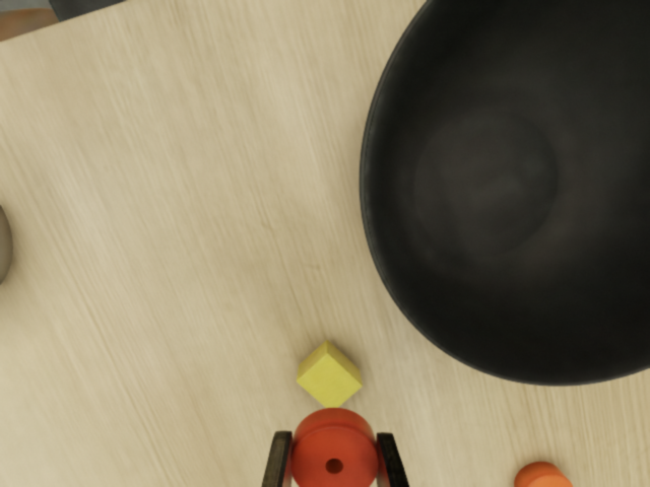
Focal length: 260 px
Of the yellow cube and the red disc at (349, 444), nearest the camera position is the red disc.
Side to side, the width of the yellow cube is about 0.04 metres.
